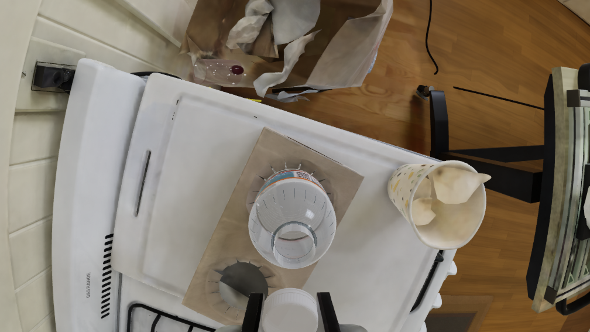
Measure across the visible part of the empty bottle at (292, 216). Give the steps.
Actual size ≈ 6.0 cm
Endpoints: (255, 199), (334, 235)
Apparent size = sqrt((334 - 255)^2 + (235 - 199)^2) = 87 px
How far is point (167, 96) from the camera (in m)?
0.36
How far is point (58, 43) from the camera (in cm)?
28.5
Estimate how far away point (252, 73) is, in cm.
67.5
